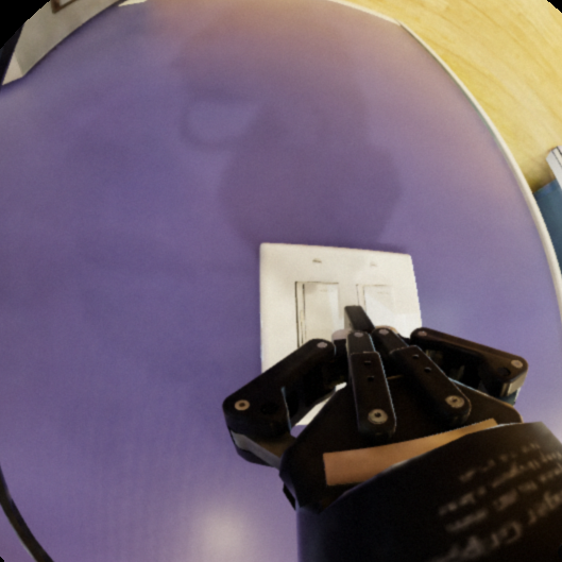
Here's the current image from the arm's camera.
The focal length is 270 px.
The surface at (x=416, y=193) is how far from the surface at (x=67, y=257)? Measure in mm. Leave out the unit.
325

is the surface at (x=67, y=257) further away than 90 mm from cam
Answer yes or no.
yes

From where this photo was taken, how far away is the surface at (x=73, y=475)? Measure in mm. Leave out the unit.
111

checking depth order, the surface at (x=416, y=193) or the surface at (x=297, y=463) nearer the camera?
surface at (x=297, y=463)

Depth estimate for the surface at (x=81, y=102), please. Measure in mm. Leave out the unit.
213

